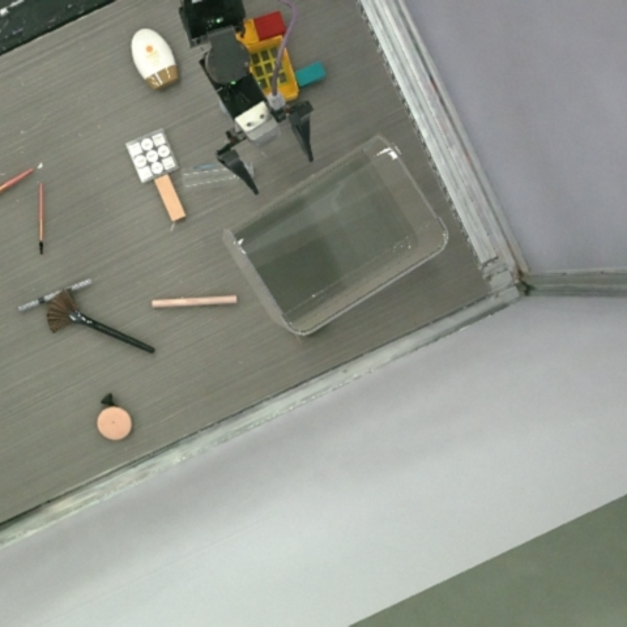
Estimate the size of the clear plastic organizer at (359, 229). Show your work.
True size ≈ 26.9 cm
Edge pixels: (253, 289), (420, 185)
Apparent size = sqrt((420 - 253)^2 + (289 - 185)^2) = 197 px
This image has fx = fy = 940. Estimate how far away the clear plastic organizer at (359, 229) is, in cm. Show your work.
Depth = focal length * true size / apparent size = 940 * 26.9 / 197 = 128.4 cm
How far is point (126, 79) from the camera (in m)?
1.55
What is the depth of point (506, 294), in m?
1.58
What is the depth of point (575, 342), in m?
1.11
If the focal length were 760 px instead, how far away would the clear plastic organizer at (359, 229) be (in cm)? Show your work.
Depth = focal length * true size / apparent size = 760 * 26.9 / 197 = 103.8 cm
